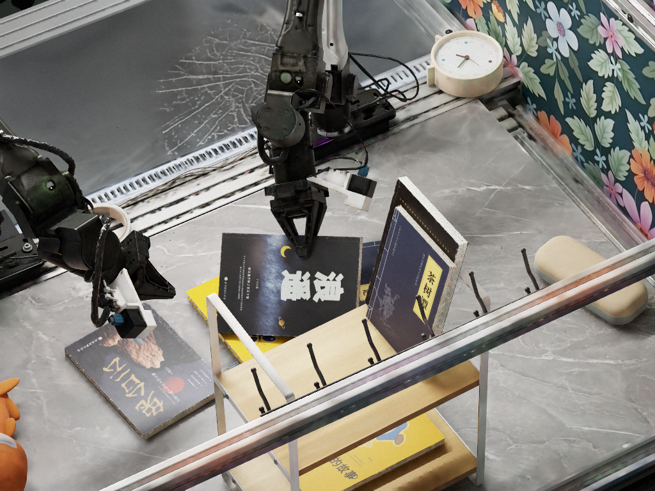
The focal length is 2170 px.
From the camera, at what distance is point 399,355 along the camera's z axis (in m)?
2.586

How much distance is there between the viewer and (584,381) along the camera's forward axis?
3.067 m

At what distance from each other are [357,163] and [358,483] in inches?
26.28

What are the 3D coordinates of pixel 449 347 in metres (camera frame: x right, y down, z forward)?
(0.145, 0.122, 2.591)

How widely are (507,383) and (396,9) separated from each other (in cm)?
84.6

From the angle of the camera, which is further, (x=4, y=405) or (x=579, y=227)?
(x=579, y=227)

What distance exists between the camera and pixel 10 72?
360.1 cm

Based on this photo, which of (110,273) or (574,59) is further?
(574,59)

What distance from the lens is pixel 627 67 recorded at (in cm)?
318.1

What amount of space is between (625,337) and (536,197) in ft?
1.025

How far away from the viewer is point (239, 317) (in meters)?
3.099

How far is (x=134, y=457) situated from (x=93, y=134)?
2.215ft

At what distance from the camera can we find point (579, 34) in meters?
3.283

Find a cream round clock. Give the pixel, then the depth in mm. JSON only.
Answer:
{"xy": [467, 58], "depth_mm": 3493}

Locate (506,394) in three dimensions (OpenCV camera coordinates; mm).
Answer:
(252, 209, 3059)

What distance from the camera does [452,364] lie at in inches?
102.48

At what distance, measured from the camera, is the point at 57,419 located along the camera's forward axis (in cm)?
307.1

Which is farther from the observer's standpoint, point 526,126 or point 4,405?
point 526,126
